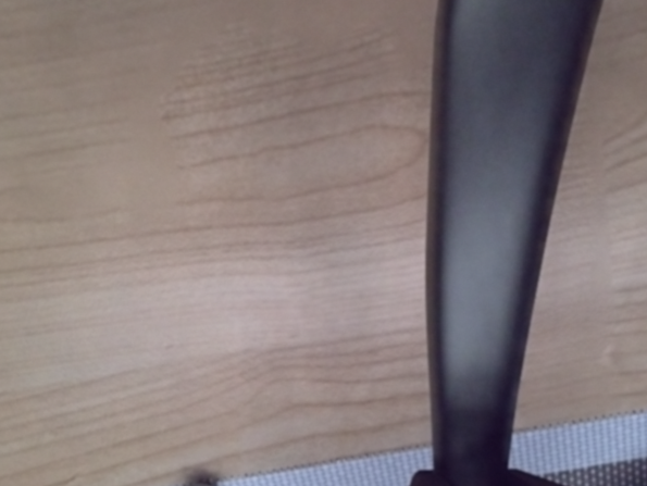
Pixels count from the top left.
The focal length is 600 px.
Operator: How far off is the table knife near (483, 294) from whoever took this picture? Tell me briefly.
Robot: 7.4 centimetres from the camera.
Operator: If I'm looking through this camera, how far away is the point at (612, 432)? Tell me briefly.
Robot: Maybe 15.4 centimetres.
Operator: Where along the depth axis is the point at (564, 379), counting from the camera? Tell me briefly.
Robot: 15.2 centimetres from the camera.
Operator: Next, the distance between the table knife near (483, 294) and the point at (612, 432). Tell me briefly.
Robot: I get 10.7 centimetres.
